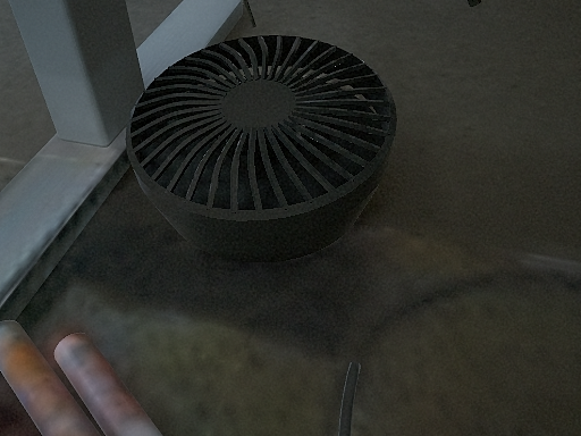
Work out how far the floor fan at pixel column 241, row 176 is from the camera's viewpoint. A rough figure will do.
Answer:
17in.
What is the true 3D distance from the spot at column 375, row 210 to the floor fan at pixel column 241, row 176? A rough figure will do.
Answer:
5in.
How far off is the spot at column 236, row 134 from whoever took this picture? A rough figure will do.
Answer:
16in.
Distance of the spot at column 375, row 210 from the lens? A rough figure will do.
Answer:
19in.
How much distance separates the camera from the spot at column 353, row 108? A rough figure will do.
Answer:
19in.
